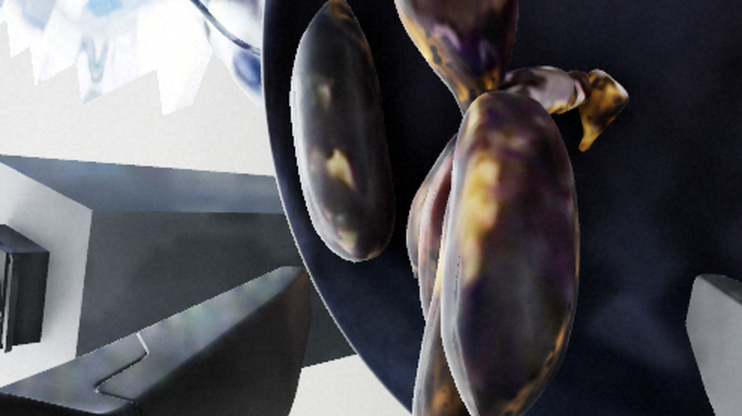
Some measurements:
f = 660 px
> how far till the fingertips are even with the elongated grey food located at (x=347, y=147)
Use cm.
12.7 cm
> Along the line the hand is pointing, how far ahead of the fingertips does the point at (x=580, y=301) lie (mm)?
92 mm
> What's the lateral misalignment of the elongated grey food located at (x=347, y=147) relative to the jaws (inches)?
left: 1.7 in
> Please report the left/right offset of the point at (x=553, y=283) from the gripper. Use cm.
right: 1.2 cm
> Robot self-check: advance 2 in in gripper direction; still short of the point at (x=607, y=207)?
yes
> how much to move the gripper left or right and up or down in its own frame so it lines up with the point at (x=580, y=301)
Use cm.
right: 3.4 cm, down: 4.9 cm
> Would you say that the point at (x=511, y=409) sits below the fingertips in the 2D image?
yes
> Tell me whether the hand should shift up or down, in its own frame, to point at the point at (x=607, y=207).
down
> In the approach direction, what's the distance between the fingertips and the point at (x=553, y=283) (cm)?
1.8 cm
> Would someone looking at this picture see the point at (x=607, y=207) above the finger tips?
yes
